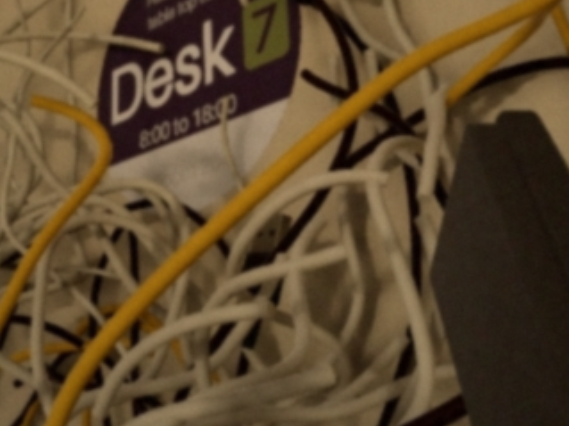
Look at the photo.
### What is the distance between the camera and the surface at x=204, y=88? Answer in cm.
around 41.2 cm

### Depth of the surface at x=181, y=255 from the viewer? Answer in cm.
around 19.4 cm

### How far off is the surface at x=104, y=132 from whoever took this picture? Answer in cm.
around 30.5 cm

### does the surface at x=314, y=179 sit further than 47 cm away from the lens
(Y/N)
N

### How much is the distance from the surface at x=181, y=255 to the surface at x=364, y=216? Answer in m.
around 0.160 m

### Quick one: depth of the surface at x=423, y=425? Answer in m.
around 0.175 m

